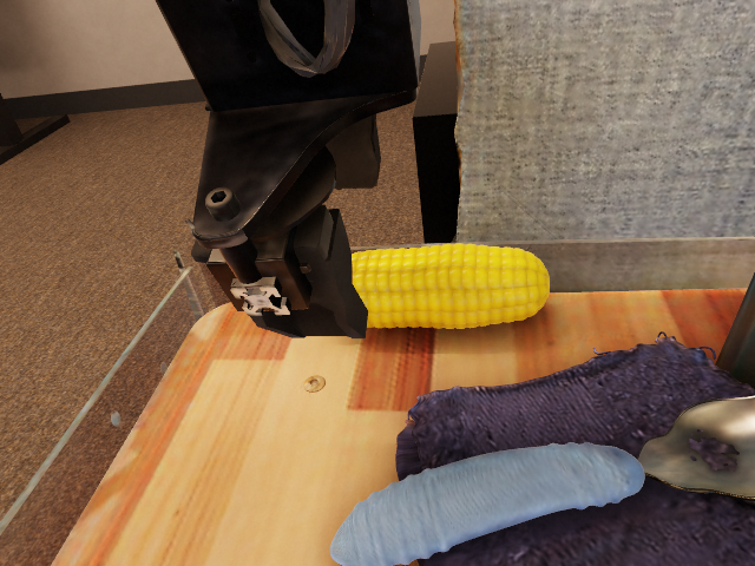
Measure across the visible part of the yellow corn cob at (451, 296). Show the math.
Real span ≈ 3.2 cm
Opposite edges: (448, 244), (454, 327)
Span in pixels = √((454 − 448)² + (327 − 244)²) = 83 px
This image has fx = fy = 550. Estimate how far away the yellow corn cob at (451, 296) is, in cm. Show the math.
Distance from the camera = focal length × real span / span in pixels = 550 × 3.2 / 83 = 21.2 cm
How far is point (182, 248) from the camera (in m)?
1.39
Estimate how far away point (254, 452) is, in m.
0.18
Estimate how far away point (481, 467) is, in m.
0.14
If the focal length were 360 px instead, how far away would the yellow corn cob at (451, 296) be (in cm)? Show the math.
Distance from the camera = focal length × real span / span in pixels = 360 × 3.2 / 83 = 13.9 cm
